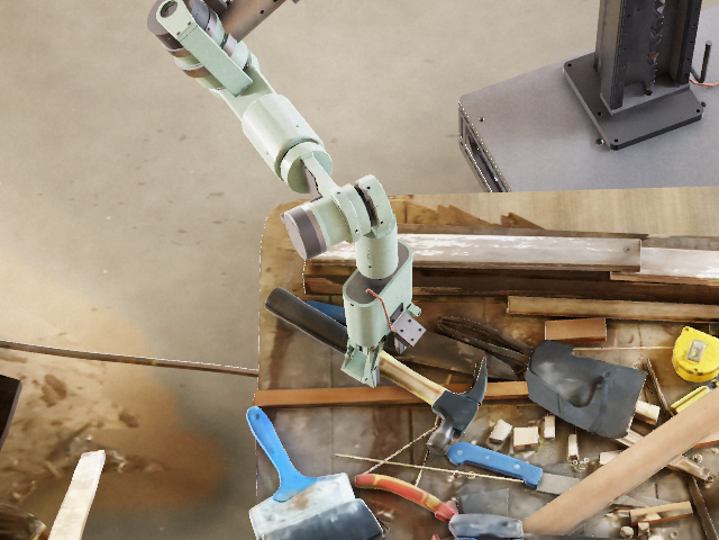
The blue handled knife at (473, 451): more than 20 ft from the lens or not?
no
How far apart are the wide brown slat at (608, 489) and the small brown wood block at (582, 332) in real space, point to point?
0.7 ft
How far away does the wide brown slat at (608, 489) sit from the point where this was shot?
7.4 ft
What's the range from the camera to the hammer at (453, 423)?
7.5 ft
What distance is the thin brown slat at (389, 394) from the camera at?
7.7 ft
